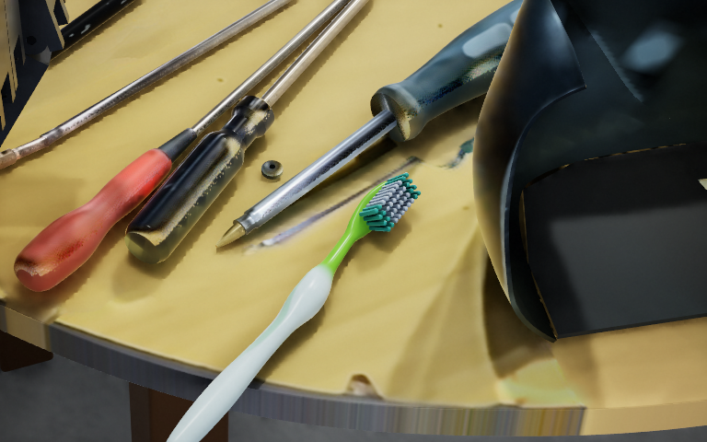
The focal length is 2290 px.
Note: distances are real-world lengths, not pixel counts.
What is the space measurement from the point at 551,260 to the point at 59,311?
0.201 meters

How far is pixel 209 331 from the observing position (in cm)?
90.8

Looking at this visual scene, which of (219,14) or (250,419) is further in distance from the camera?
(250,419)

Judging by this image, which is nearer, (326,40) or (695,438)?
(326,40)

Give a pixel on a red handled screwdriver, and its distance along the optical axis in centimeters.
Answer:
(55, 250), 90.5 centimeters

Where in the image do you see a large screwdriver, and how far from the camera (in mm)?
(456,78), 971 mm

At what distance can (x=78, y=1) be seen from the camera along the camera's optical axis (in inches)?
40.35

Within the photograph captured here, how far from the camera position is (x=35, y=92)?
0.987 meters

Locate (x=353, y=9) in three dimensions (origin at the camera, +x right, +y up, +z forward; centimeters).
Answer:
(0.0, 9.4, 101.6)

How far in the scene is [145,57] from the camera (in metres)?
1.004

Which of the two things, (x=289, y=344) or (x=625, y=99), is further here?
(x=625, y=99)

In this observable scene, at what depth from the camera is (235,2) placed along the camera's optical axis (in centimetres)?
102.9

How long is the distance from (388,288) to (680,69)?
15.7 cm

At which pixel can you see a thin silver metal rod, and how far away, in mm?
(263, 11), 1019 mm

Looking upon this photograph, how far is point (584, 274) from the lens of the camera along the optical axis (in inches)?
36.63

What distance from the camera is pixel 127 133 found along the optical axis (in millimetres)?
975

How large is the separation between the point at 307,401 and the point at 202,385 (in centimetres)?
4.2

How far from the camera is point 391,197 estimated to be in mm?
939

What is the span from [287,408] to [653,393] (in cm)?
14.4

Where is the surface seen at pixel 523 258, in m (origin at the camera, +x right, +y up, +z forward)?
(0.069, -0.015, 0.933)
